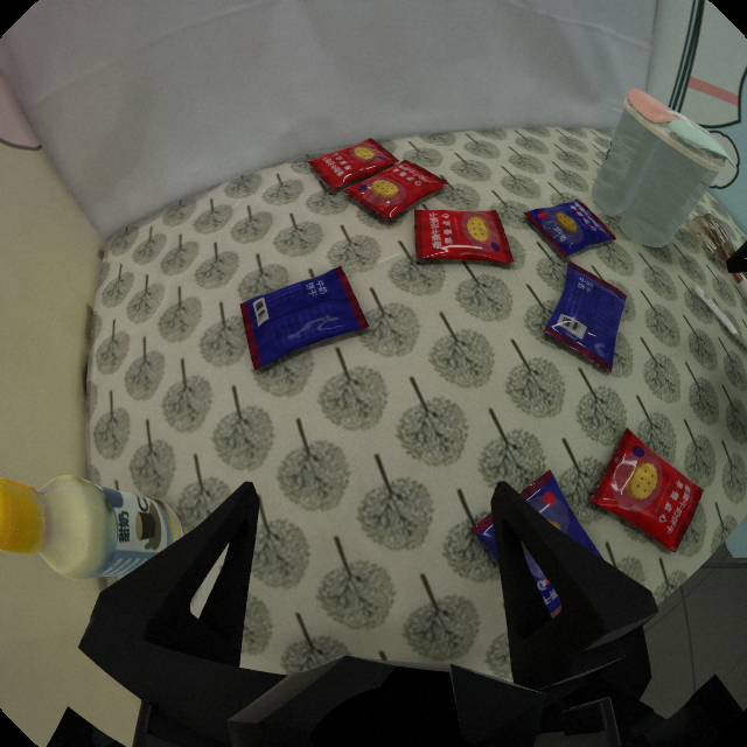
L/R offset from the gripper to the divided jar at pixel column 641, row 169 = 0.289 m to the right
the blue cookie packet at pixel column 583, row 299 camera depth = 0.260 m
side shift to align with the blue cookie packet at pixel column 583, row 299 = 0.183 m to the right
